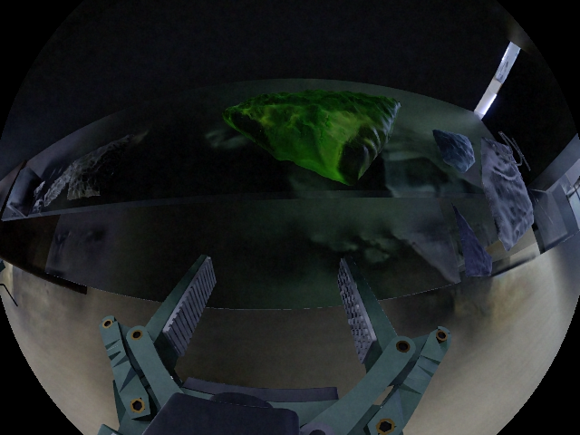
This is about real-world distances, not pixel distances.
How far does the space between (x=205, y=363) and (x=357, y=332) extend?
100.8 centimetres

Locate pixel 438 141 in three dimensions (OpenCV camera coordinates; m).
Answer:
(0.262, -0.134, 0.283)

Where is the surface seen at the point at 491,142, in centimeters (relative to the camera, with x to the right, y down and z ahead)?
(40.6, -15.1, 25.4)

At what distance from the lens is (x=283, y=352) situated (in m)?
0.79

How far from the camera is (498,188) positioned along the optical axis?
0.738 ft

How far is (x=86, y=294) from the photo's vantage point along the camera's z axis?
82.8 centimetres

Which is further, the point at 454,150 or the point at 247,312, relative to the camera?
the point at 247,312

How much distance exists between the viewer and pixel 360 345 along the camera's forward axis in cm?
8.0

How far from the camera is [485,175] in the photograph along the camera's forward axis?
0.795 ft

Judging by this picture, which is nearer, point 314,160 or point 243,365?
point 314,160

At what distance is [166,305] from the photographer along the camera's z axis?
8.4 cm

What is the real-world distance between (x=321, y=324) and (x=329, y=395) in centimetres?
92.0

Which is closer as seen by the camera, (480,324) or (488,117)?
(488,117)

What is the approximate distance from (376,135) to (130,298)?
1.31 metres

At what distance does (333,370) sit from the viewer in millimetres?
745

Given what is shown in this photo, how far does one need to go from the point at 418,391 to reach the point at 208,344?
1.02 m

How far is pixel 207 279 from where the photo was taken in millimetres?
126
